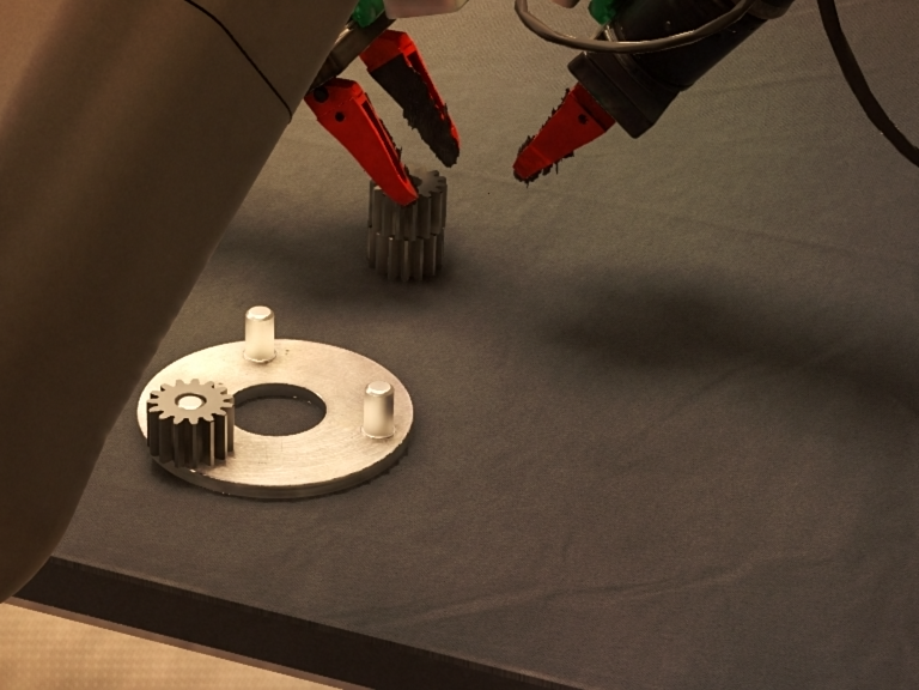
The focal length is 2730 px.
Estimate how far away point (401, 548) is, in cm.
127.7
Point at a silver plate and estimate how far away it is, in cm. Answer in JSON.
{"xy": [294, 468], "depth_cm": 131.7}
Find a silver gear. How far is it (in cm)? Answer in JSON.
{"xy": [205, 442], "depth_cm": 131.1}
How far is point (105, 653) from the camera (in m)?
2.664
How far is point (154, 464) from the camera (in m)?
1.330
